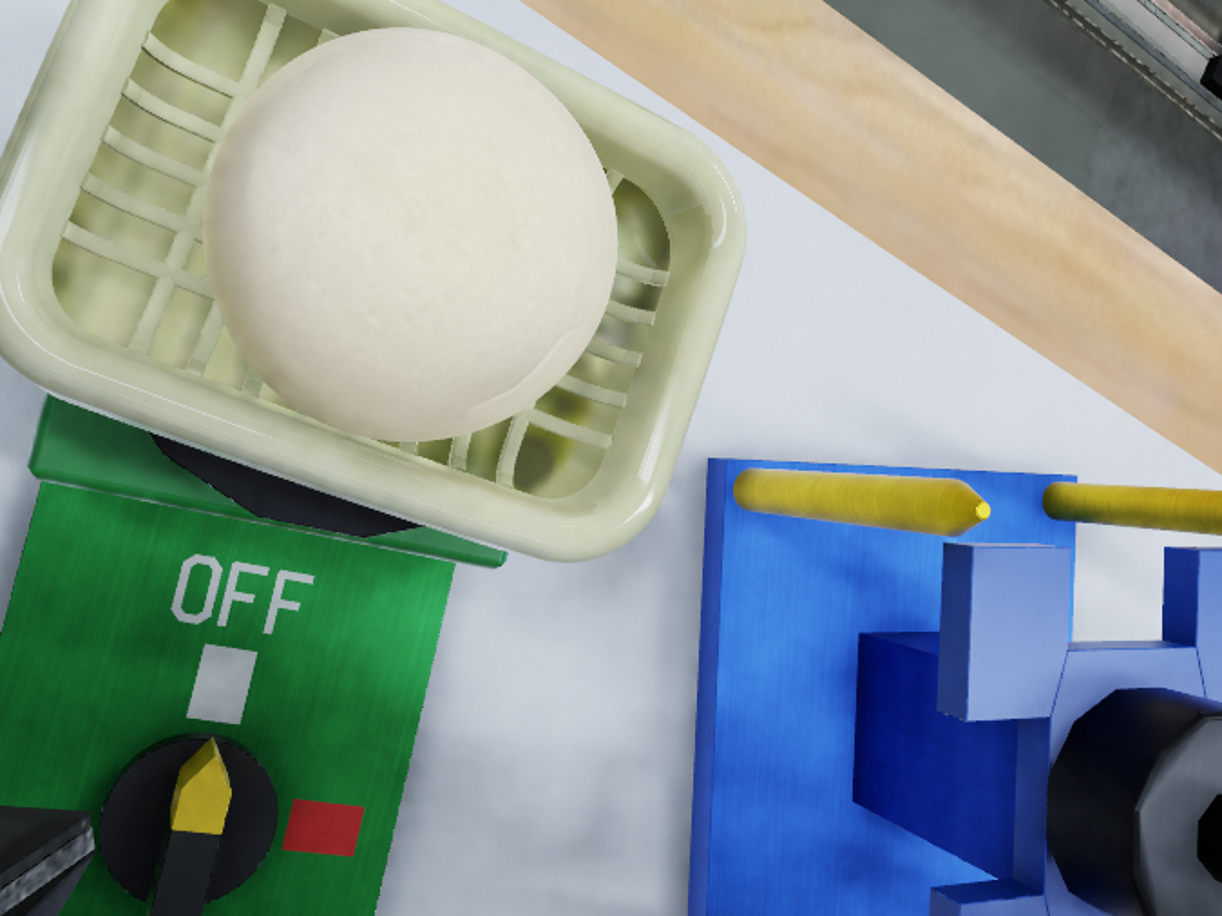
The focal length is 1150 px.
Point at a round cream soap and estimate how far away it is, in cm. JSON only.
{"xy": [444, 167], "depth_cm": 17.4}
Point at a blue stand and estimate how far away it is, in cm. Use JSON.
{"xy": [824, 625], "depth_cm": 38.0}
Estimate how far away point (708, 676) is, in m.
0.370
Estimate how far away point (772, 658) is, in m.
0.372
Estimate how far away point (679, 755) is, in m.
0.375
